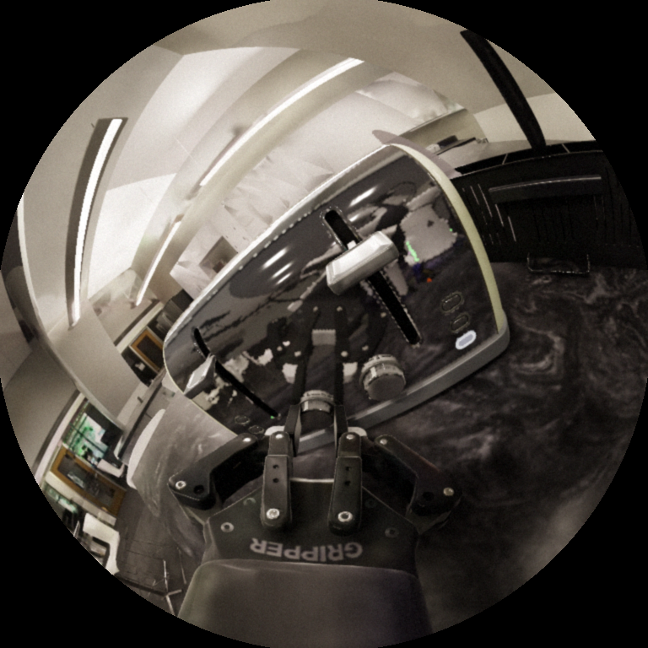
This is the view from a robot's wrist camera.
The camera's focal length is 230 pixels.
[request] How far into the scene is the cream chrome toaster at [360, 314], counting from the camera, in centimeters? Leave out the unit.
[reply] 12.5
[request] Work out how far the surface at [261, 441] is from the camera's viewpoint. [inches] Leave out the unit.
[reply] 4.6
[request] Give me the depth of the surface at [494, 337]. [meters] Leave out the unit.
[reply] 0.132
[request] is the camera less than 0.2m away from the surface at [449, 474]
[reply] yes
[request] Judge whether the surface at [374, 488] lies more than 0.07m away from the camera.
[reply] yes
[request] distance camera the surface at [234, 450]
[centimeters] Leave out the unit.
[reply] 10.1
